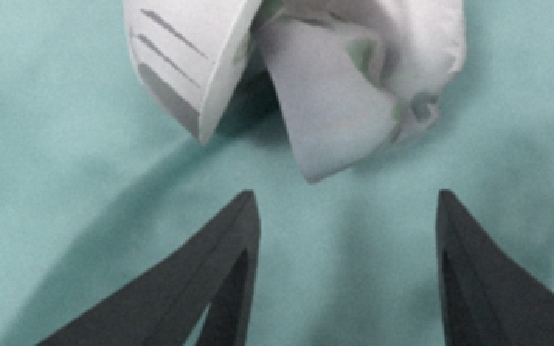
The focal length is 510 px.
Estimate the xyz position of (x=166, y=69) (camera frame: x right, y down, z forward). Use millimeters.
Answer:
(-28, -28, 144)

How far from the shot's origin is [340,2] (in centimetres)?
16.0

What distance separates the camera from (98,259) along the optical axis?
0.204 m

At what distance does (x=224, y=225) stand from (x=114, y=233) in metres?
0.107

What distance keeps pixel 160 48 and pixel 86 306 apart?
0.105 meters

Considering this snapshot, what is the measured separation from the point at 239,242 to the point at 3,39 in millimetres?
216

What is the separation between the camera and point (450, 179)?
7.99 inches

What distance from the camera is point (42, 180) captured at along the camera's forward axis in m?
0.230

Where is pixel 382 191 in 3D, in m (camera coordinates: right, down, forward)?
(0.044, 0.008, 0.204)

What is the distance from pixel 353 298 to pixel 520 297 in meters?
0.111

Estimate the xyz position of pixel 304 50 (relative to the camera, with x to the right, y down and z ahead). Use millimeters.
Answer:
(9, -36, 149)

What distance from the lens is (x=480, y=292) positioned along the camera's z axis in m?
0.082

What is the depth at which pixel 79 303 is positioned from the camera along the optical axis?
19.8 cm

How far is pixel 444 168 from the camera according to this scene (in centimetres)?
20.6

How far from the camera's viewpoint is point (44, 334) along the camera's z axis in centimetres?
19.3

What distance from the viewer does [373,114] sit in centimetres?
15.2

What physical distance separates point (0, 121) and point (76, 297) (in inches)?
3.82
